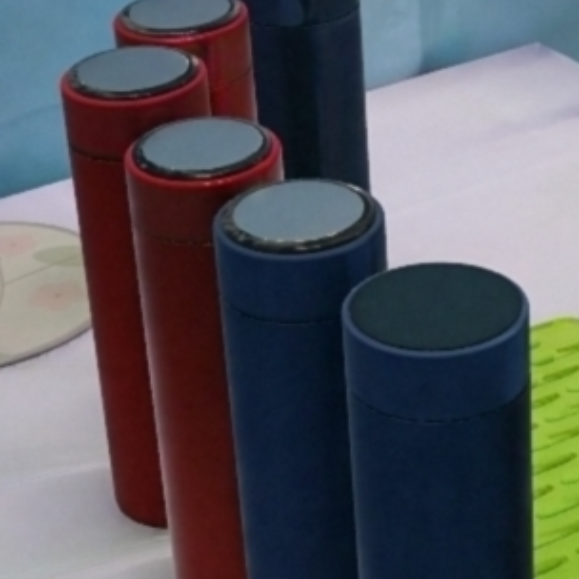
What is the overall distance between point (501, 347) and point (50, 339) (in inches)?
19.23

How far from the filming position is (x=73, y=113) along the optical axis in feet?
2.74

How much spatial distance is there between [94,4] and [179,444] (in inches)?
19.03

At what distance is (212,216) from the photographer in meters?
0.77

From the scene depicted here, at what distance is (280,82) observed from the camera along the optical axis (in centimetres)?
97.5

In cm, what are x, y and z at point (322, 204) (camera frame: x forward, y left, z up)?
(72.0, -1.2, 3.1)

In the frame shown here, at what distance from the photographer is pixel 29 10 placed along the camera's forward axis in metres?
1.22

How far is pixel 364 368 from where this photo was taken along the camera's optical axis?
0.65 m

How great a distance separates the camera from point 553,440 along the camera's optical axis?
0.96 m

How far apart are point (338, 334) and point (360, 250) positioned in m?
0.03

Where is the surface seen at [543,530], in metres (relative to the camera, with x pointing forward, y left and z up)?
(0.894, -0.116, -0.110)

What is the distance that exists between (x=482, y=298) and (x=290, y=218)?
0.289 feet

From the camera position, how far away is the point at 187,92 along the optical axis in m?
0.83

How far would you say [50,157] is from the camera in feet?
4.17

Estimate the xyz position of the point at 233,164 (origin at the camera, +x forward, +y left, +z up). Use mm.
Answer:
(767, 22, 49)

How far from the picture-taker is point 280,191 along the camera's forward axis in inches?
28.81
